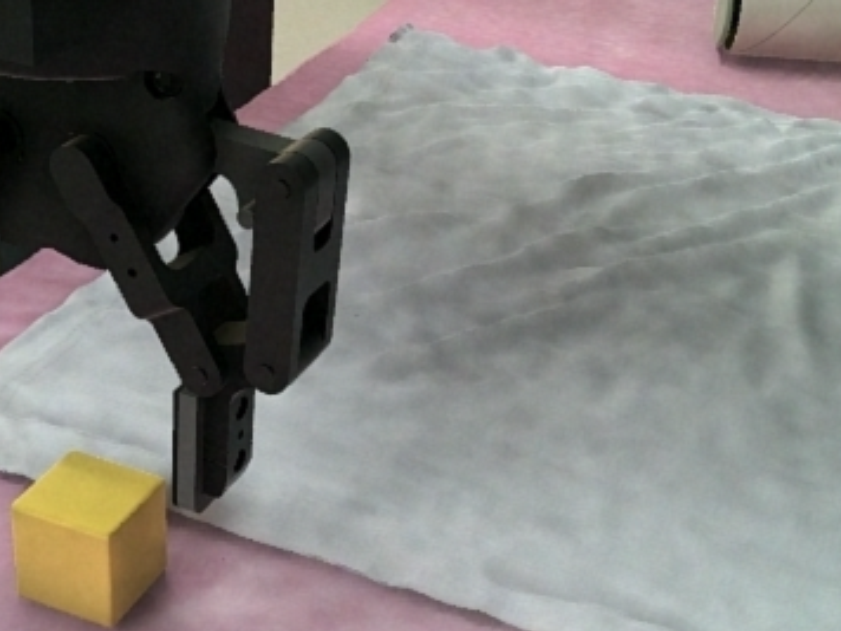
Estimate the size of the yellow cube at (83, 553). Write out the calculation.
Physical size ≈ 4.3 cm
Edges: (64, 611), (113, 463)
Apparent size = √((113 − 64)² + (611 − 463)²) = 156 px
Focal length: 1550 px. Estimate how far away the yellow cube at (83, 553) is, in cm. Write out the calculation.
Depth = focal length × physical size / apparent size = 1550 × 4.3 / 156 = 42.7 cm
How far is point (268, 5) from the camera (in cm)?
104.9
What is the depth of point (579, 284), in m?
0.605
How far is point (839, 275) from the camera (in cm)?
63.5
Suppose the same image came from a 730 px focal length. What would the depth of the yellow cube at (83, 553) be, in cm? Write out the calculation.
Depth = focal length × physical size / apparent size = 730 × 4.3 / 156 = 20.1 cm
